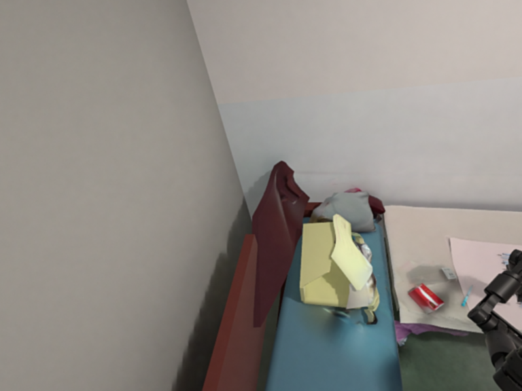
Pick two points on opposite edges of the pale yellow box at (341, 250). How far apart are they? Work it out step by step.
True span ≈ 52.5 cm
Edge pixels: (338, 306), (343, 217)
Span in the image = √((343 − 338)² + (306 − 217)²) = 89 px
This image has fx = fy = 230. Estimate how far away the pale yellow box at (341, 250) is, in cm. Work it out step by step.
Distance = focal length × true span ÷ span in the image = 230 × 52.5 ÷ 89 = 135.7 cm
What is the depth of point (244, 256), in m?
1.16
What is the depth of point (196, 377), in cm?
132.8
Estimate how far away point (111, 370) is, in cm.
79.4
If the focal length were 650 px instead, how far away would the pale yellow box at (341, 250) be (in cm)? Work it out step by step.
Distance = focal length × true span ÷ span in the image = 650 × 52.5 ÷ 89 = 383.4 cm
